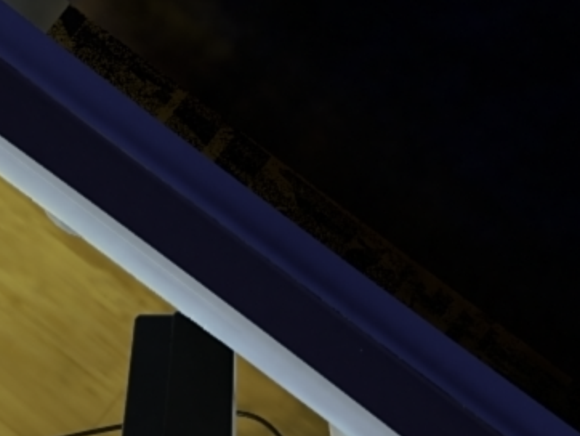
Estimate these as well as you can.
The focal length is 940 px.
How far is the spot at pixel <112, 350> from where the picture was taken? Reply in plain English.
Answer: Estimated at 1.28 m.
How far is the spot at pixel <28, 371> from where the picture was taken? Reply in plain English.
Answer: Estimated at 1.28 m.
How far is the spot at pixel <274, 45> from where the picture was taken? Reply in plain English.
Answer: Estimated at 0.64 m.
